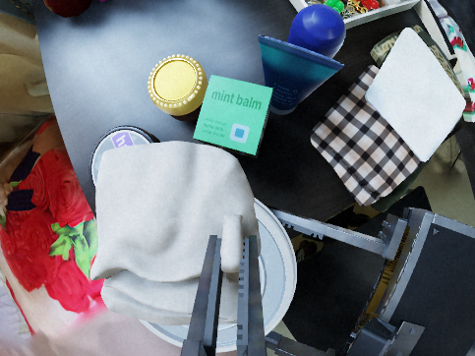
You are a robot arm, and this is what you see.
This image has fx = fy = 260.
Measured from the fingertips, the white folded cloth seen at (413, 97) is 23.5 cm away.
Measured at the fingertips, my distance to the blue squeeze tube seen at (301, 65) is 11.7 cm.
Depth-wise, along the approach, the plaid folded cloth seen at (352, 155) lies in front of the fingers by 13.5 cm.
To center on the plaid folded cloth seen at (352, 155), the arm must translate right.
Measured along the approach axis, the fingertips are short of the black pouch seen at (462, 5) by 19.4 cm.
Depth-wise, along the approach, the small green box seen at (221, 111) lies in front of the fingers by 8.7 cm.
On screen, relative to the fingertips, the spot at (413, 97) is higher.
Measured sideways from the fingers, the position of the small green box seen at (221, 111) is 1.2 cm left.
